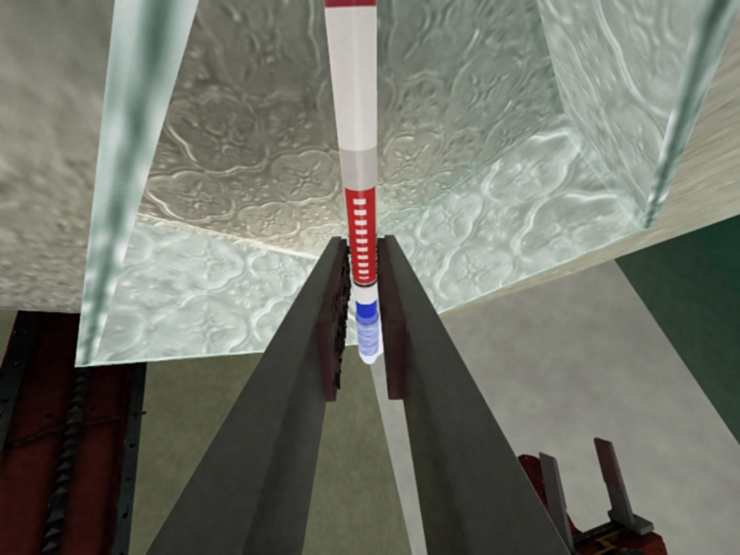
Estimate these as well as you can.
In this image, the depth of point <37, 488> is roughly 31.3 cm.
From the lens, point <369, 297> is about 10.4 cm away.
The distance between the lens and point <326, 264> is 6.8 cm.
